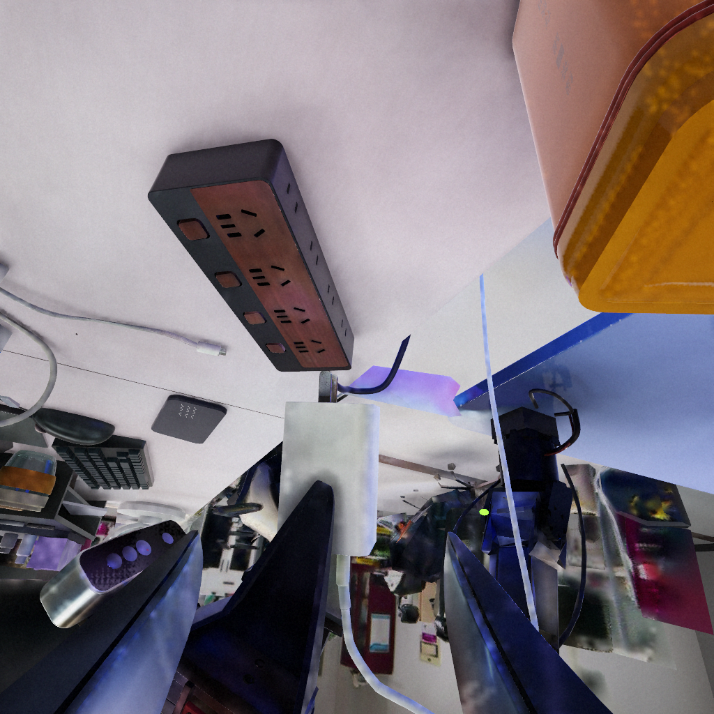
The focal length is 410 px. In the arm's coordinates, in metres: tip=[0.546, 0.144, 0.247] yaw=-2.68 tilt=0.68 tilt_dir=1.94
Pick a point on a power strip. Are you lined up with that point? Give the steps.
Power strip: pixel (231, 192)
Spot straight below the gripper: (372, 110)
Offset right in the image ≈ -0.067 m
Offset up in the image ≈ -0.025 m
Image right, in the arm's axes = (cos(yaw), sin(yaw)) = (cos(-2.68), sin(-2.68)) = (-0.895, -0.445)
Image up, in the arm's axes = (-sin(yaw), cos(yaw)) = (0.445, -0.895)
Move = offset right × image right + offset up × image up = -0.067 × (-0.895, -0.445) + (-0.025) × (0.445, -0.895) = (0.049, 0.052) m
Goal = tip + move = (0.546, 0.144) + (0.049, 0.052) = (0.595, 0.196) m
Distance to move = √(0.049² + 0.052²) = 0.071 m
Lined up (within 0.02 m)? 0.071 ≥ 0.02, so no
